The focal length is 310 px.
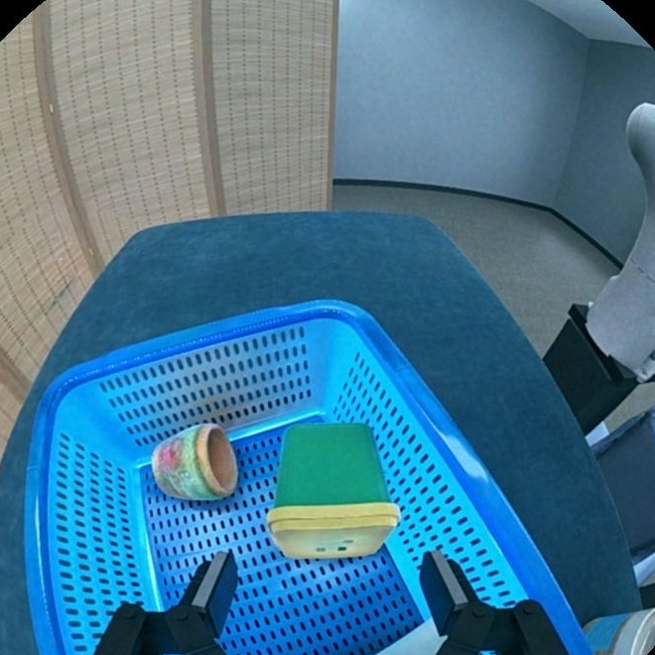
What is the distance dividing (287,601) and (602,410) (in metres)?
0.59

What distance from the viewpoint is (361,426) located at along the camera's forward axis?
185mm

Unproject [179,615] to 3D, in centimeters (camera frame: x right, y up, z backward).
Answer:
(-4.9, -9.3, -5.9)

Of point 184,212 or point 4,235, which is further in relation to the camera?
point 184,212

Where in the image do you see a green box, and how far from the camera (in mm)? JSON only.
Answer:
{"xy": [342, 465], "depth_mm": 159}

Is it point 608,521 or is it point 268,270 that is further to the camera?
point 268,270

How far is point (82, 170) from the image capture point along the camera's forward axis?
26.92 inches

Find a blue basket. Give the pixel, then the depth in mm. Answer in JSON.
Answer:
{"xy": [75, 419], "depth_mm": 173}

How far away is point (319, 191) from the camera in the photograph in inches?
49.22

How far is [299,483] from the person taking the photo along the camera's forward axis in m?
0.15

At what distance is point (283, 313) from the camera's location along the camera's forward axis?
229 millimetres

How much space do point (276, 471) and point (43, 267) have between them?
1.00 metres

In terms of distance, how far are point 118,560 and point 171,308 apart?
332 mm

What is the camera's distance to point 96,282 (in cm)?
45.5

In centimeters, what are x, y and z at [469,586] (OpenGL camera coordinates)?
(5.7, -10.0, -8.0)

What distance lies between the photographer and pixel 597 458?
0.35 metres

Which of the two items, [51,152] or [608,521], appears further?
[51,152]

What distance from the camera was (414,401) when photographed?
174 millimetres

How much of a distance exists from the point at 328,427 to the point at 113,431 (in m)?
0.18
